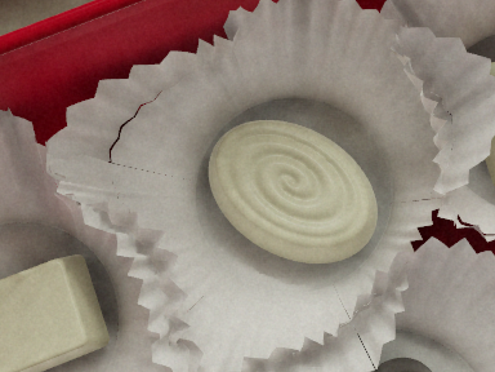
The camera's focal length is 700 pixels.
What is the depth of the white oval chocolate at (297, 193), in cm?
14.4
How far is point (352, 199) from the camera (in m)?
0.142
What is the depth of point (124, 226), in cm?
13.4
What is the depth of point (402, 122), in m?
0.153
